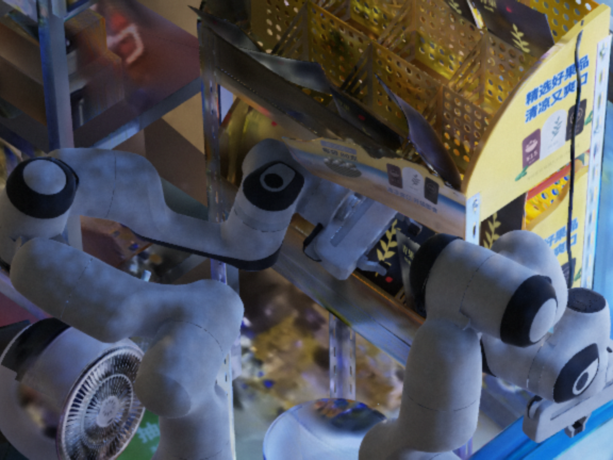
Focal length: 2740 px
the spot at x=448, y=83 depth: 14.1 feet
depth reading for the spot at x=209, y=0: 14.8 feet
the spot at x=209, y=0 to the spot at x=322, y=169 straight line: 1.2 feet
